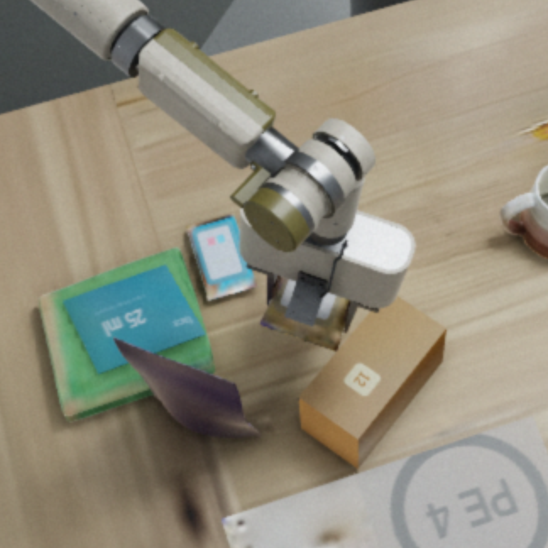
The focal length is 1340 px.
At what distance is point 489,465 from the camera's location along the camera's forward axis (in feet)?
4.447

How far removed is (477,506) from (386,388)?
0.497ft

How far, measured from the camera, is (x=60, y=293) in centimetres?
144.8

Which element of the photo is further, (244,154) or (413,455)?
(413,455)

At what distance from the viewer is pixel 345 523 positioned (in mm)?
1335

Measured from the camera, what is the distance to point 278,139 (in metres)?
1.002

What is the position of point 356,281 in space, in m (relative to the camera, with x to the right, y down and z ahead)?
(0.071, 0.007, 1.163)

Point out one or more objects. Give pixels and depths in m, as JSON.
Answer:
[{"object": "brown box", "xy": [357, 394], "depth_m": 1.316}, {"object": "purple bag", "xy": [164, 378], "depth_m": 1.284}, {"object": "small blue packet", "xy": [219, 261], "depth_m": 1.464}]

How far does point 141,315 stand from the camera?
1421 mm

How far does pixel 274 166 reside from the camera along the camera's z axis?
0.998m

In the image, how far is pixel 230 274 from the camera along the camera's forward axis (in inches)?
57.29

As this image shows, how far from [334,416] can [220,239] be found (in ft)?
0.892

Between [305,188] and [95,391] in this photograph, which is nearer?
[305,188]

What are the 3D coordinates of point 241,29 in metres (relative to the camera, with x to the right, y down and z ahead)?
(-0.053, -0.392, 2.140)

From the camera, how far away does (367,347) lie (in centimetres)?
134.1

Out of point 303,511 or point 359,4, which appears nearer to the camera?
point 303,511

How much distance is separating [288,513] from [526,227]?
406 millimetres

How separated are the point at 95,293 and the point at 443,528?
0.439 meters
